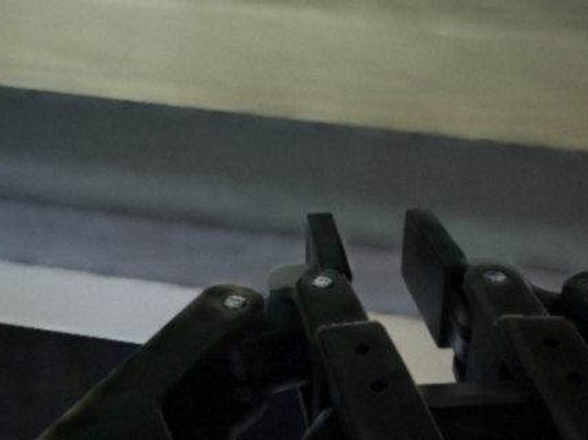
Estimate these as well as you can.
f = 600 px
estimated 3D distance, the spot at pixel [43, 392] to the spot at pixel [134, 98]: 45.6 inches
the spot at pixel [134, 98] camera range: 5.3 inches
the spot at pixel [557, 439] depth: 3.2 inches
the spot at pixel [244, 116] depth value: 11.8 inches
